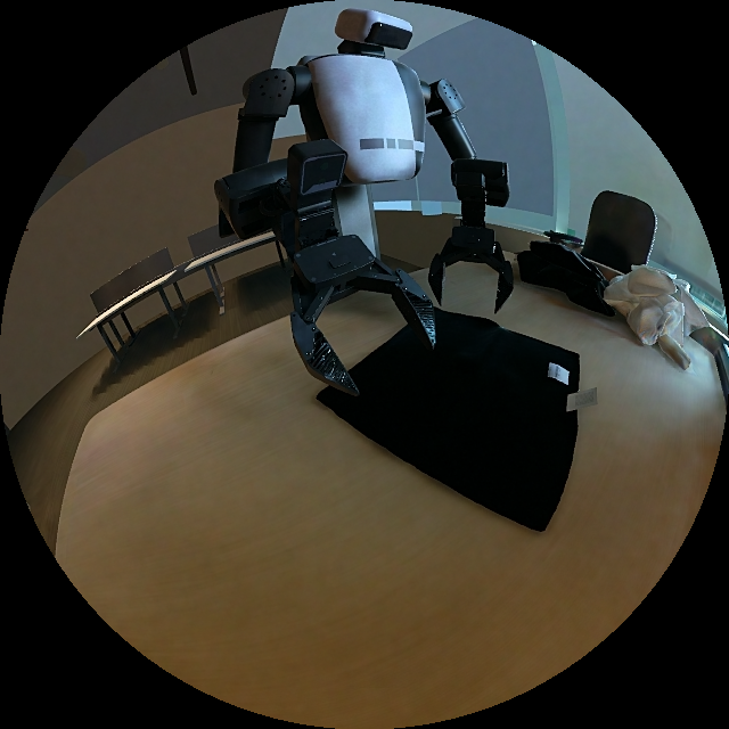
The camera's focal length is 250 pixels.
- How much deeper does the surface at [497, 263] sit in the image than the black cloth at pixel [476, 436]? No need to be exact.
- roughly 12 cm
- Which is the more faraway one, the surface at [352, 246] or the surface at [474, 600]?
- the surface at [352, 246]
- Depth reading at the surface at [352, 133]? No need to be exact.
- roughly 35 cm
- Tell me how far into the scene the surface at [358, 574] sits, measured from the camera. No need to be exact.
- roughly 16 cm
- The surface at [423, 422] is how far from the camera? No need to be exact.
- roughly 28 cm
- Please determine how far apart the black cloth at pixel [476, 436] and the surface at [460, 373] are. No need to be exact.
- roughly 11 cm
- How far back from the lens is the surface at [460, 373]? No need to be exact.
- roughly 33 cm
